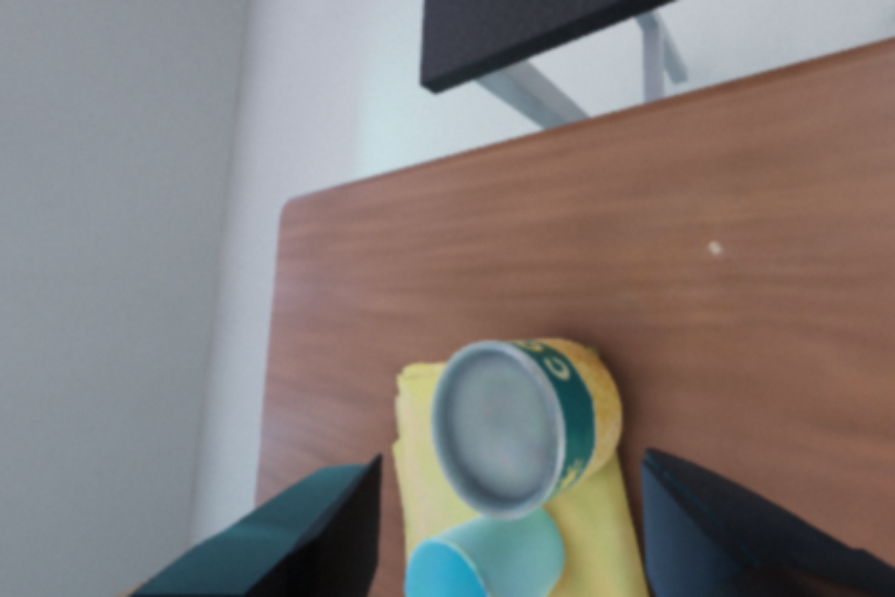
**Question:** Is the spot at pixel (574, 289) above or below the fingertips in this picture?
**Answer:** The spot at pixel (574, 289) appears above the fingertips in the picture.

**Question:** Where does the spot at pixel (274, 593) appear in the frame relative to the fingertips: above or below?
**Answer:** The spot at pixel (274, 593) appears below the fingertips in the frame.

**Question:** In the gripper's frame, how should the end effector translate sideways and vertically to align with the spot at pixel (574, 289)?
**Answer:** In the gripper's frame, pointing the fingers straight at the spot at pixel (574, 289) calls for a shift of 3.9 centimetres to the right and 5.3 centimetres up.

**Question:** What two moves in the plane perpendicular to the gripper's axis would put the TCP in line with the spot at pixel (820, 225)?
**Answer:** Move the gripper 12.3 centimetres to the right and 7.4 centimetres up.

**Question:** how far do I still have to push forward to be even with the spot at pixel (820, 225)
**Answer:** 6.8 centimetres or so.

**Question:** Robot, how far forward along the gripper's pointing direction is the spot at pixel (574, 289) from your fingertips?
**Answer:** Looks like 13.1 centimetres.

